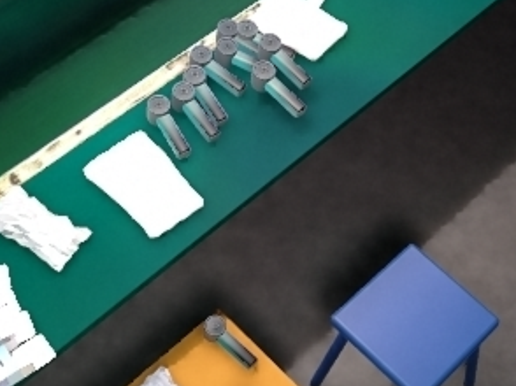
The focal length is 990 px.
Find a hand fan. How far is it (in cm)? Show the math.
Position in the image: (186, 97)
Edges: (175, 84), (208, 141)
Apparent size = sqrt((208 - 175)^2 + (141 - 84)^2) = 66 px
Physical size: about 14.7 cm
Distance from the camera = focal length * physical size / apparent size = 990 * 14.7 / 66 = 220.5 cm
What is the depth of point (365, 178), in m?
3.023
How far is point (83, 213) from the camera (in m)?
2.030
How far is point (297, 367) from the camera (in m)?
2.686
